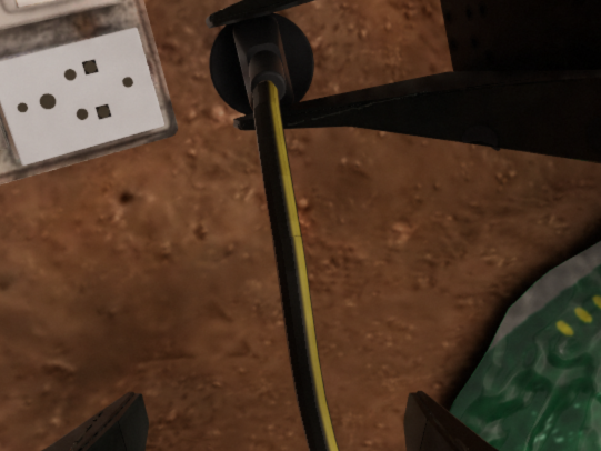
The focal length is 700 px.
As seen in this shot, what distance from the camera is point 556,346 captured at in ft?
1.404

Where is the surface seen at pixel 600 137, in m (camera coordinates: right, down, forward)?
(0.067, -0.020, 0.156)

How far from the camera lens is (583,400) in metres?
0.443

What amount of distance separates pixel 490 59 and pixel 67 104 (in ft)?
0.561

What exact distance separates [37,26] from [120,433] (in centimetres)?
20.9

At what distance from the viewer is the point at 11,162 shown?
11.40 inches

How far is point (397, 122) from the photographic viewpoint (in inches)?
7.55

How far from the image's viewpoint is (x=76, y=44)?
284mm

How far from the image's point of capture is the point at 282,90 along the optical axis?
192 millimetres

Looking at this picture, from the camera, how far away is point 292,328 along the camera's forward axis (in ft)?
0.526

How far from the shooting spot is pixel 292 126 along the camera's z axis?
0.206 metres

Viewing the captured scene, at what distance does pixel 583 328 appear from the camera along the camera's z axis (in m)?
0.431

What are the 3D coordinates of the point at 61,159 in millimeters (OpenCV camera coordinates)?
(-101, -28, 295)

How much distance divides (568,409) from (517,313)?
0.076m

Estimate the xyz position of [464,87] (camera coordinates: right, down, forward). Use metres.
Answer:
(0.043, -0.036, 0.182)
